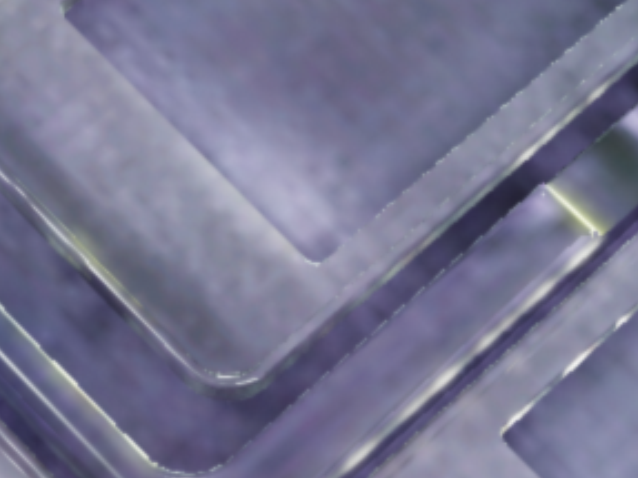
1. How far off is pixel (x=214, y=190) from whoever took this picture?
30.5 centimeters
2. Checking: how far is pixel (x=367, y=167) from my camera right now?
31.1 centimeters
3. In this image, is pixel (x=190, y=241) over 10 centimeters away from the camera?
yes
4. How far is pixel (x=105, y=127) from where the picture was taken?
30.7 centimeters
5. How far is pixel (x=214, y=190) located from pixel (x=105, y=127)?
1.4 centimeters
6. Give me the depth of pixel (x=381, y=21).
31.8 centimeters
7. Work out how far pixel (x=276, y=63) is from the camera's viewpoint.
31.5 centimeters
